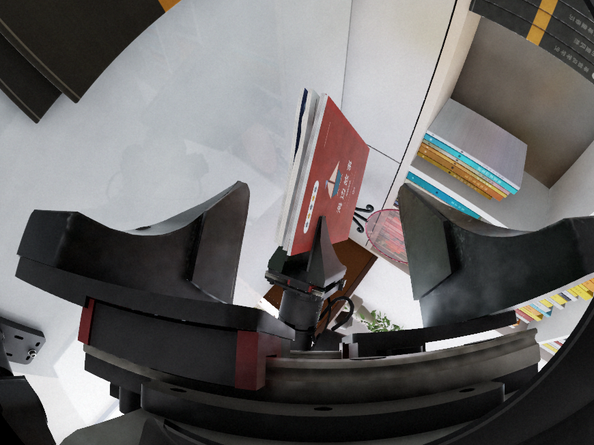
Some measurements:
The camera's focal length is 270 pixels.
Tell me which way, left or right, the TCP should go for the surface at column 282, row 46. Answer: left
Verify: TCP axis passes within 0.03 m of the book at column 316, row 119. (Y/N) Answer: N
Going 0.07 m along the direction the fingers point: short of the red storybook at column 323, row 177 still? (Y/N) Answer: Y
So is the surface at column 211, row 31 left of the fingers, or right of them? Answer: left
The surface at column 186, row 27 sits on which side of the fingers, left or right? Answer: left
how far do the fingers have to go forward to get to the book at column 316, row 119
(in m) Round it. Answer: roughly 0.12 m
